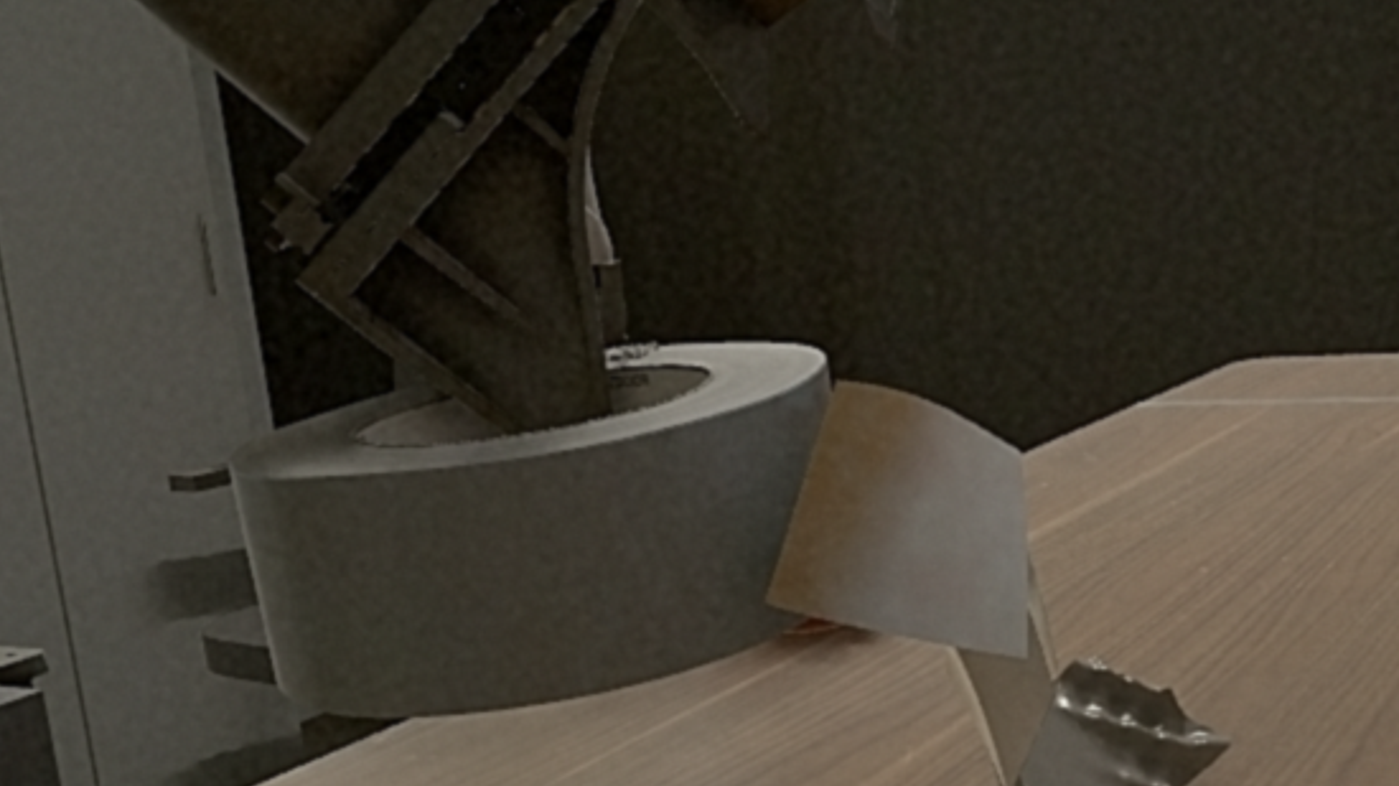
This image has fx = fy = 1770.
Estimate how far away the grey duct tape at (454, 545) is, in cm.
36.5
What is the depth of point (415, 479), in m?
0.337
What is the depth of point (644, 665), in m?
0.350
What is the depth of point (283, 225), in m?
0.391
